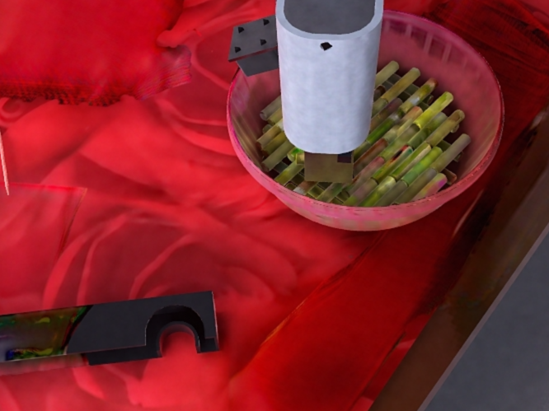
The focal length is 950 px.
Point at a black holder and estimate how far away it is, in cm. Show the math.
Position in the image: (147, 323)
Opposite edges: (43, 309), (50, 370)
Apparent size = √((50 − 43)² + (370 − 309)²) = 61 px
Actual size ≈ 3.7 cm
Distance from the camera = focal length × actual size ÷ apparent size = 950 × 3.7 ÷ 61 = 57.6 cm
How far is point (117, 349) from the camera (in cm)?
56.8
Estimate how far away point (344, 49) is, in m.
0.42
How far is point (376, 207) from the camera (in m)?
0.55
